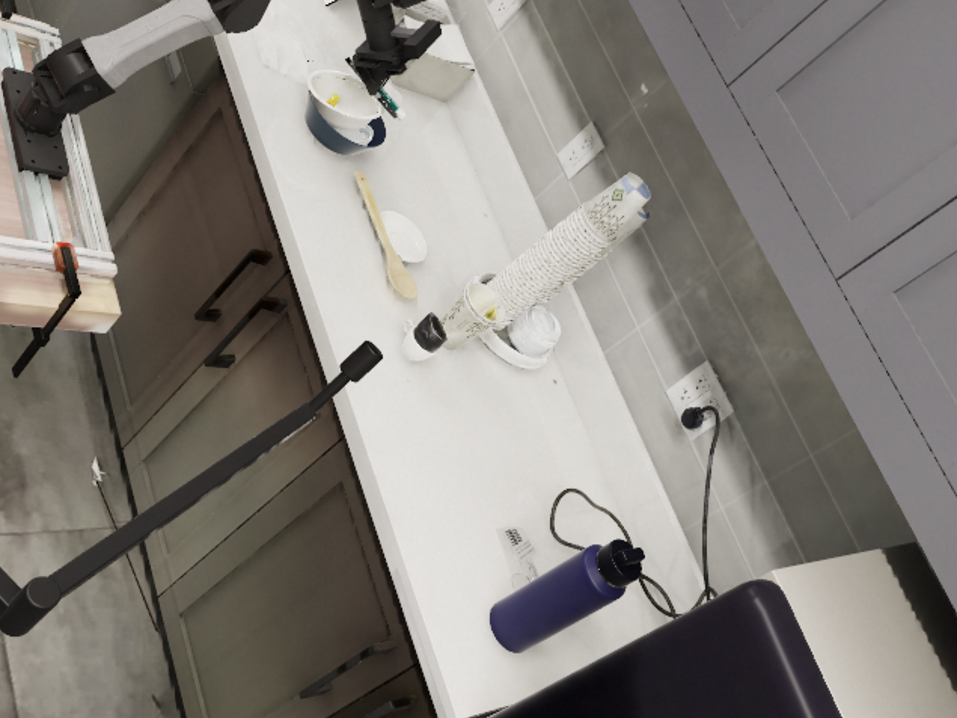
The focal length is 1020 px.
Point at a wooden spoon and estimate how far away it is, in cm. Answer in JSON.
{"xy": [406, 281], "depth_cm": 190.7}
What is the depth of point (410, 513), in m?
1.639
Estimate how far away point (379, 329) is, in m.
1.823
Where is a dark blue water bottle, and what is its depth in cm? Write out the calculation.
Pixel: (582, 578)
Edges: (539, 576), (569, 627)
Size in pixels = √((569 − 539)² + (627 − 576)²) = 59 px
Physical size ≈ 9.0 cm
Distance = focal length × physical size / size in pixels = 1020 × 9.0 / 59 = 155.6 cm
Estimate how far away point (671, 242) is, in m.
2.025
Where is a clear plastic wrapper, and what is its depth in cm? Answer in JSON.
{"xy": [522, 570], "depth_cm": 172.7}
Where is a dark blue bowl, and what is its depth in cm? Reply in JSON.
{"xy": [345, 145], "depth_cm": 196.6}
